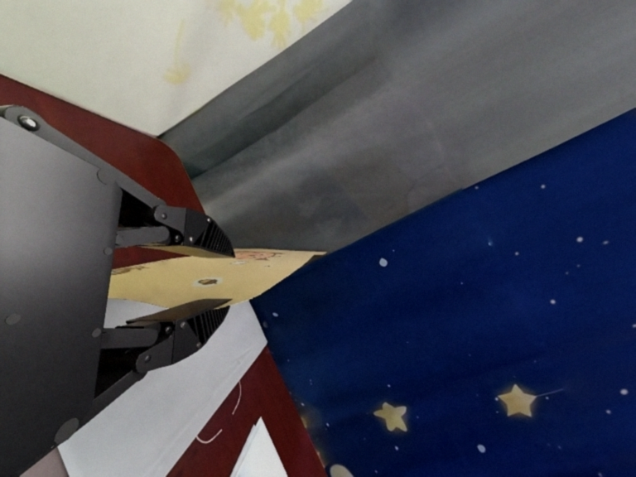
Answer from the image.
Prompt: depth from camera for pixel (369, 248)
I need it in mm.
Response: ~427 mm

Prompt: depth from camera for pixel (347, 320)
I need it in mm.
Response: ~449 mm

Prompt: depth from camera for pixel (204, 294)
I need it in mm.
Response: ~181 mm

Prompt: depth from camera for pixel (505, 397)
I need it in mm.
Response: ~405 mm

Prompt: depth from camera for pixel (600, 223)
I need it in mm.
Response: ~351 mm

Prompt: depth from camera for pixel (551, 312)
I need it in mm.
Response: ~374 mm

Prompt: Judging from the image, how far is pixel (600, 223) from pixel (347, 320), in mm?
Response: ~479 mm

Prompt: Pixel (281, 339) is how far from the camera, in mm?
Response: ~481 mm

